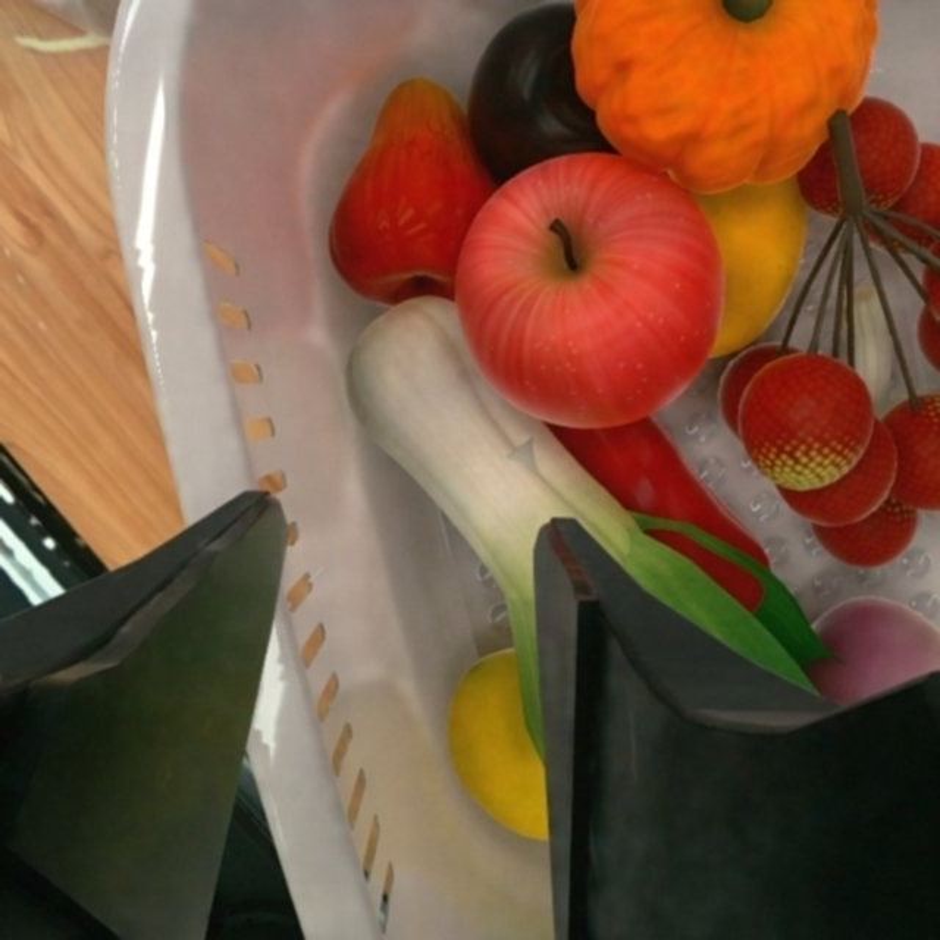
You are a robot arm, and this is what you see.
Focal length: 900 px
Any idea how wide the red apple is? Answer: About 7.3 cm.
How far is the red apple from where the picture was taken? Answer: 23.6 cm.
